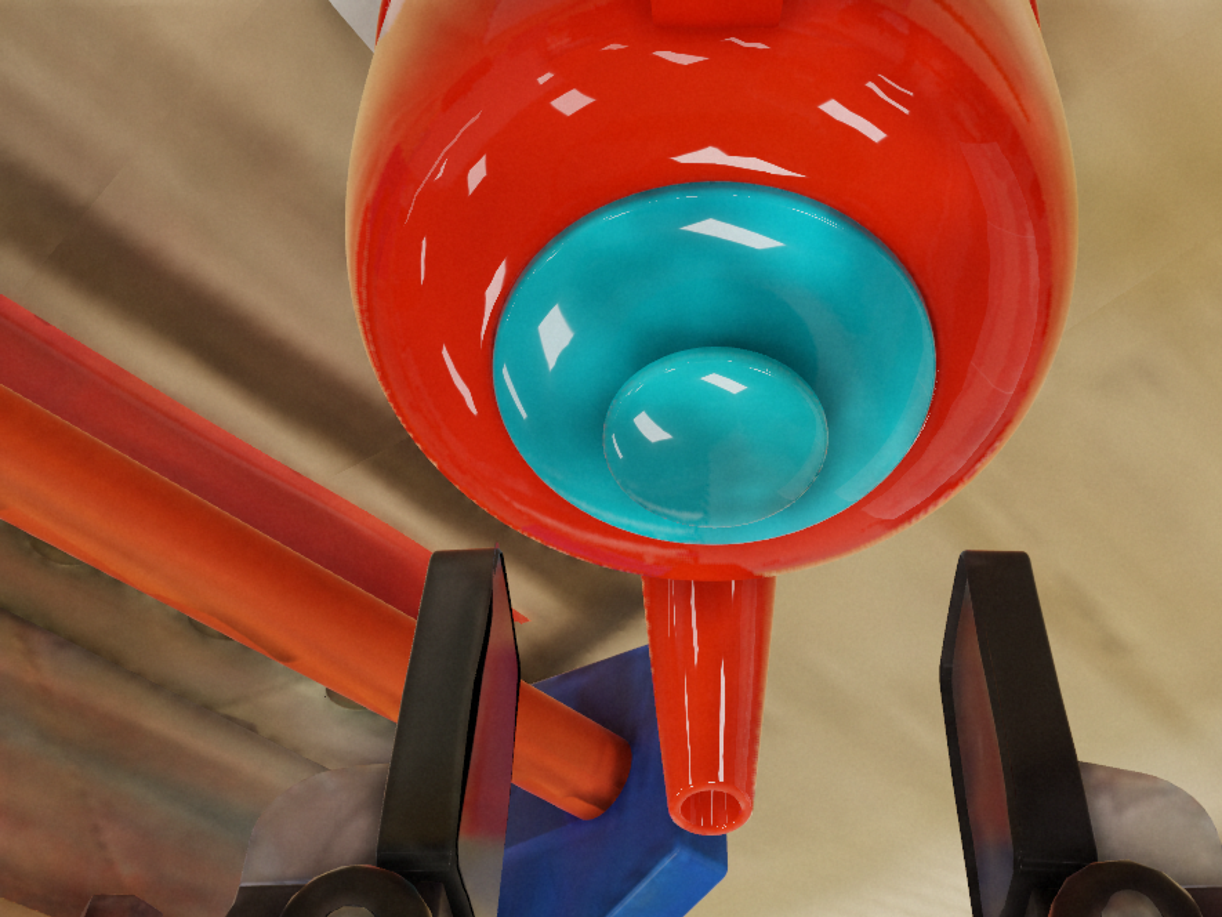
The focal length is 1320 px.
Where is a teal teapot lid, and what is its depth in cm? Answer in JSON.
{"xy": [721, 322], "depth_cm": 15.8}
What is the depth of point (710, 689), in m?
0.22
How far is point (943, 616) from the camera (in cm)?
34.7
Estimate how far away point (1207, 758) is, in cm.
39.1
